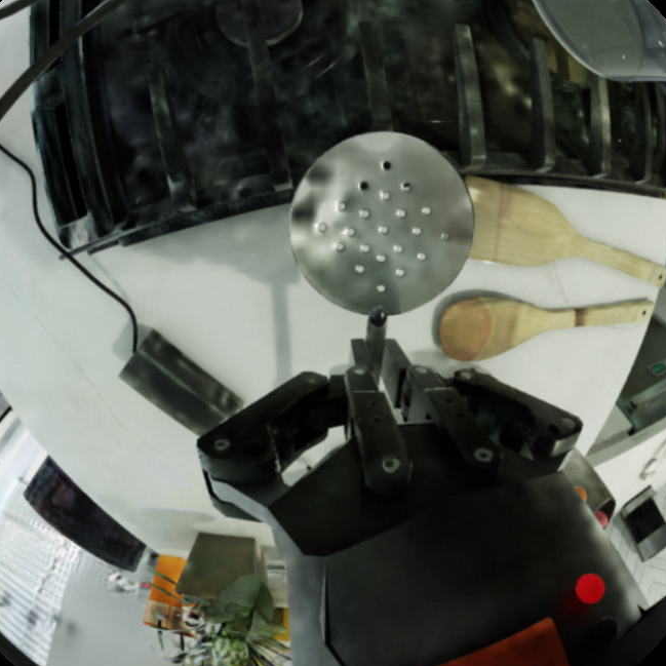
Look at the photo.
Tell me the distance from the viewpoint to the point at (516, 231). [millimetres]
about 202 mm
The point at (655, 273) is how far from the camera, in millimetres?
about 219 mm
The black stovetop near (184, 198) vs the steel skimmer near (320, 200): how much deeper into the scene is the first, in millimetres?
about 36 mm
Would the thin cable near (44, 233) be farther from the viewpoint than the black power adapter near (187, 392)? (yes/no)
no
Which is closest to the camera between the potted plant near (229, 579) and the wooden utensil near (488, 326)?
the wooden utensil
Which would the camera see as farther away: the point at (333, 516) or the point at (233, 126)?
the point at (233, 126)
So how far away from us is the point at (405, 291) in this picture, in millimetres?
about 151 mm
State how much farther from the camera the point at (87, 362) is than the point at (280, 228). [millimetres]
about 56 mm
